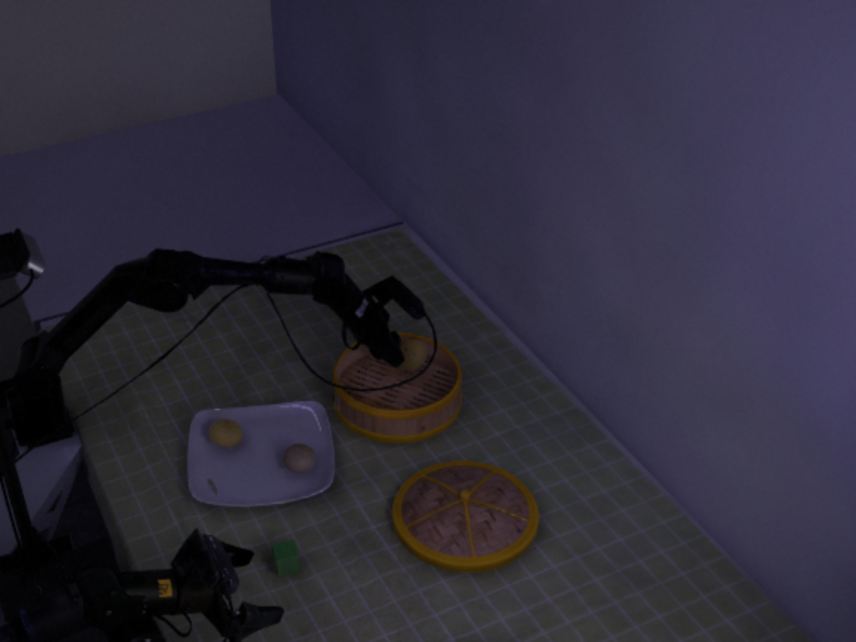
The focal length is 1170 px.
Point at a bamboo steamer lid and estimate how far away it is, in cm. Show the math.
Position in the image: (449, 522)
Endpoints: (392, 516), (539, 516)
Size in pixels = 539 - 392 = 147 px
Real size ≈ 22.0 cm
Depth = focal length × real size / size in pixels = 1170 × 22.0 / 147 = 175.1 cm
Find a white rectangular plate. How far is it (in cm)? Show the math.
Position in the image: (253, 477)
Endpoints: (187, 461), (334, 449)
Size in pixels = √((334 - 187)² + (461 - 449)²) = 147 px
Real size ≈ 24.0 cm
Depth = focal length × real size / size in pixels = 1170 × 24.0 / 147 = 191.0 cm
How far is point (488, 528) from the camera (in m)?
1.73
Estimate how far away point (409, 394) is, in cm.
198.9
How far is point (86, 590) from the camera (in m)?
1.39
